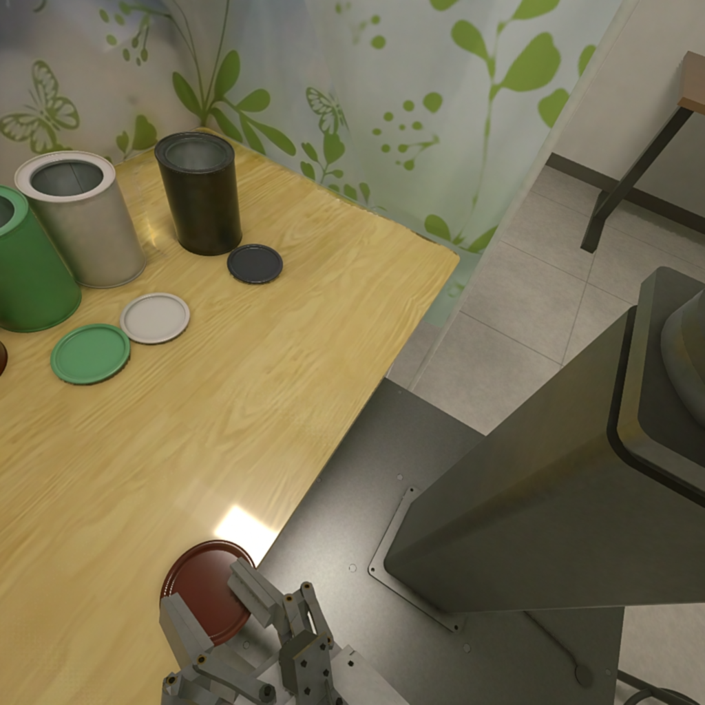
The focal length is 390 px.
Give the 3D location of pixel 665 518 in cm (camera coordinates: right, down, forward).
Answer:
(17.7, 9.4, 22.1)

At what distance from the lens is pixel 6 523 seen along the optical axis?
37.5cm

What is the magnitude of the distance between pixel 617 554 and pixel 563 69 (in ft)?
1.617

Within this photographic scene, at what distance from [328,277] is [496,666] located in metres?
0.683

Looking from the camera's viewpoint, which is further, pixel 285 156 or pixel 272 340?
pixel 285 156

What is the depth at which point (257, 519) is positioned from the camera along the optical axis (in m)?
0.411

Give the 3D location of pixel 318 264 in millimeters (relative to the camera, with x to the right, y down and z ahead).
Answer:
(-56, -146, 642)

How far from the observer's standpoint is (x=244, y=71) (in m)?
0.673

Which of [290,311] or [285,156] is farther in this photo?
[285,156]

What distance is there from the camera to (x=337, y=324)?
1.891 feet

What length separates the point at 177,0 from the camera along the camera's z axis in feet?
1.963

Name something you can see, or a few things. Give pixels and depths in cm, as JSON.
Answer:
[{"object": "white lid", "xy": [151, 312], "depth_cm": 53.3}, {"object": "black jar", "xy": [191, 173], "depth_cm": 49.9}, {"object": "green lid", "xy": [90, 342], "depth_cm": 49.1}, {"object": "black lid", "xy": [264, 262], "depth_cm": 62.0}]

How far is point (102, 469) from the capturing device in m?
0.415

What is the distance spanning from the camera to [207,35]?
634 mm

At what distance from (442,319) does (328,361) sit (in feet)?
1.319

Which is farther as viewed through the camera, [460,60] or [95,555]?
[460,60]

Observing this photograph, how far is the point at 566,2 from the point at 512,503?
19.59 inches

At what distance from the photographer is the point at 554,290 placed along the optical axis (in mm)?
1849
